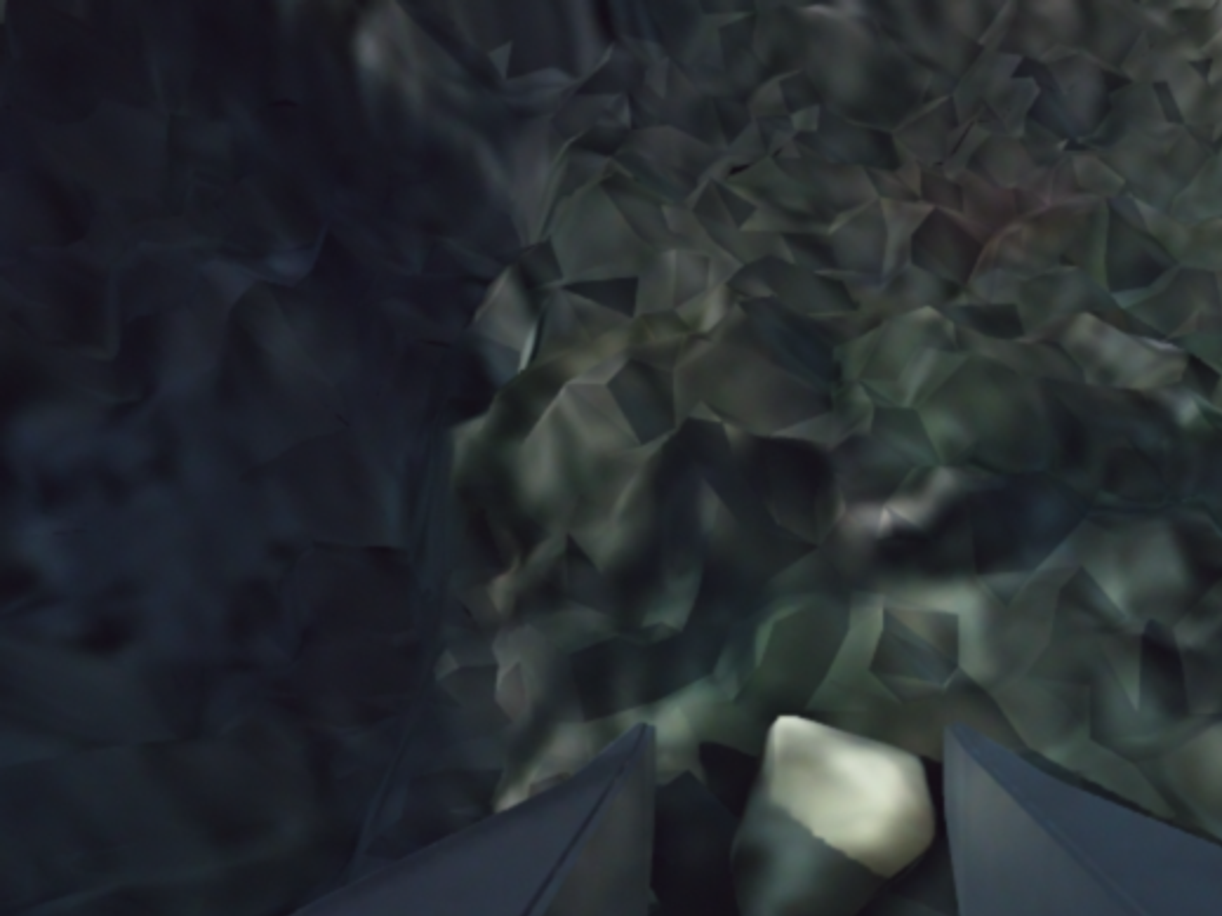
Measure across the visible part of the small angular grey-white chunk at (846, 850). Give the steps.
True size ≈ 2.4 cm
Edges: (739, 819), (910, 870)
Apparent size = √((910 - 739)² + (870 - 819)²) = 178 px
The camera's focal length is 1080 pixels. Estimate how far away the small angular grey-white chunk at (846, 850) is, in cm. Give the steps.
Depth = focal length · true size / apparent size = 1080 · 2.4 / 178 = 14.6 cm
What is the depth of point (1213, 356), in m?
0.244
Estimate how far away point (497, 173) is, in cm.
26.1
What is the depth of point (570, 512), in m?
0.185
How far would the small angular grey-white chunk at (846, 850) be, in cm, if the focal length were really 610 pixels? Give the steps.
Depth = focal length · true size / apparent size = 610 · 2.4 / 178 = 8.2 cm
